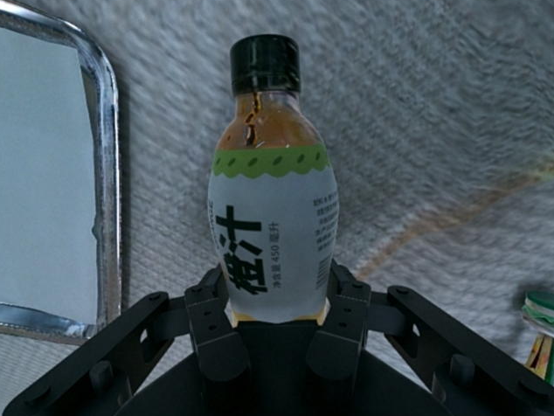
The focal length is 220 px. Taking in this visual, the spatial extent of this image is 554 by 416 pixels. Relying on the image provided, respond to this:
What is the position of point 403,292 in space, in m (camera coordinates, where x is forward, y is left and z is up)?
(0.096, -0.056, -0.038)

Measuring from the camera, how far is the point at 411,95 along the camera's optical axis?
0.16m

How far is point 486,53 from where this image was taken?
15.2cm

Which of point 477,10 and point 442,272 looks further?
point 442,272

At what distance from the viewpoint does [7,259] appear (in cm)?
17.9

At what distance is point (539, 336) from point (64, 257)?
415 millimetres

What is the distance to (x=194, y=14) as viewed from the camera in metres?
0.14

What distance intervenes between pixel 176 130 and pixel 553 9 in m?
0.25

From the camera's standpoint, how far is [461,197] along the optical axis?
176 mm

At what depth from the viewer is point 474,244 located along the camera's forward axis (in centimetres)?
18.6

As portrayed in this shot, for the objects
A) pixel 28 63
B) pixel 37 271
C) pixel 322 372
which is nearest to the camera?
pixel 322 372

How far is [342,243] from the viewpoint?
0.18 m

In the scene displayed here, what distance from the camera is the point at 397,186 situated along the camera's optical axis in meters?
0.17

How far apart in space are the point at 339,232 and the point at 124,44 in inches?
7.79

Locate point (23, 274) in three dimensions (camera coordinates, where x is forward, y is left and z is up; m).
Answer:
(0.182, 0.224, -0.060)

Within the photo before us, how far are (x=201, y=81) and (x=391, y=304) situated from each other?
172 millimetres

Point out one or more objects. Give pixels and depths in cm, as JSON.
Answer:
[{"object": "orange drink bottle", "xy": [280, 170], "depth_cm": 8.7}]

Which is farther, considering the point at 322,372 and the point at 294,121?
the point at 294,121
